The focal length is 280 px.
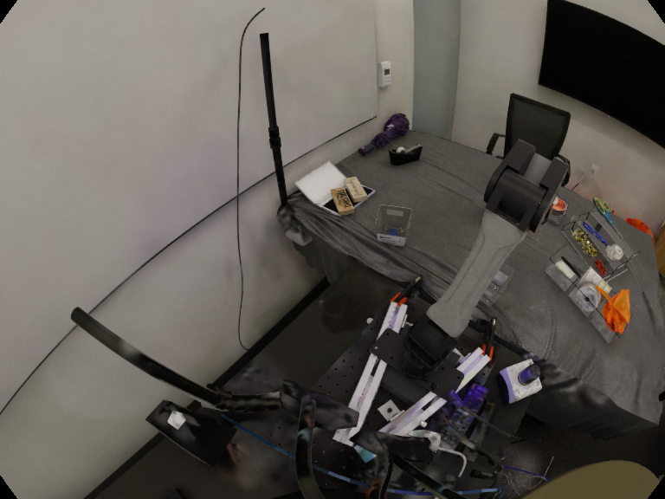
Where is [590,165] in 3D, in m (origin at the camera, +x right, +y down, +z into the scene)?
(2.148, -0.704, 1.519)

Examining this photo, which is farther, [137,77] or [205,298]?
[205,298]

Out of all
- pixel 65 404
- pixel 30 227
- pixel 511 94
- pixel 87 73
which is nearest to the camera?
pixel 87 73

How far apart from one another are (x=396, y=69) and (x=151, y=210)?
1274mm

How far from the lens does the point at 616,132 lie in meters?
1.181

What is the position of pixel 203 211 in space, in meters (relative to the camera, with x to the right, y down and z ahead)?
(-0.395, -0.115, 0.776)

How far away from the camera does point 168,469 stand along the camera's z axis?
16.11 inches

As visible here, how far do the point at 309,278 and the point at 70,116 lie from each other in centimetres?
124.3

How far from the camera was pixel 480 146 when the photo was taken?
2.228 metres

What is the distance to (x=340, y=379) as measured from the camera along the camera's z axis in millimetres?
545

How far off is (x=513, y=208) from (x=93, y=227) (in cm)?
86.8

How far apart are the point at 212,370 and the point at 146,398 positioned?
349mm

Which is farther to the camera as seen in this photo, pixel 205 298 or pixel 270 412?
pixel 205 298

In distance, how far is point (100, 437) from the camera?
67.5 cm

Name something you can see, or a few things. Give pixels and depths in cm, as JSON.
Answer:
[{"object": "clear container", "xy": [397, 237], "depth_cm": 77.4}, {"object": "black tape dispenser", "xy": [409, 158], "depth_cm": 111.6}]

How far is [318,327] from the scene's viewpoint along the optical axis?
0.660m

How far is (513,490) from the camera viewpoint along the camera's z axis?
2.307 ft

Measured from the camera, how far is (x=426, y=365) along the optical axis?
437 mm
